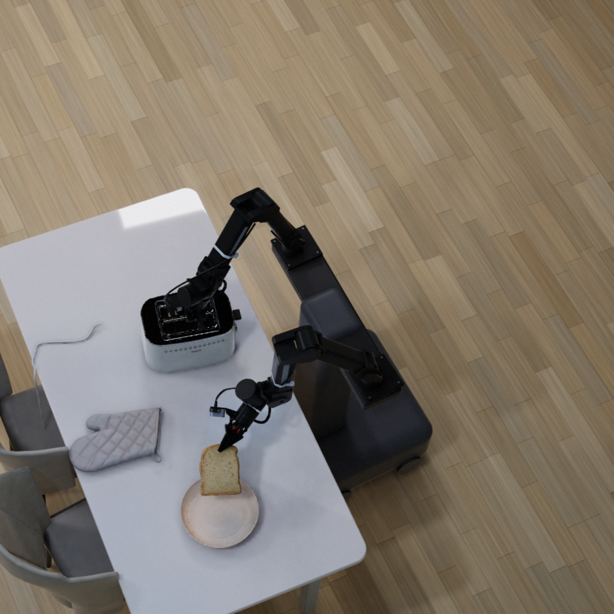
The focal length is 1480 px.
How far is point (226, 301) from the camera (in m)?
4.489
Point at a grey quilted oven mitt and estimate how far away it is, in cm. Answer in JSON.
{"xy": [97, 451], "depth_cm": 437.7}
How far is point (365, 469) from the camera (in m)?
4.995
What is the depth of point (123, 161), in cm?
582.2
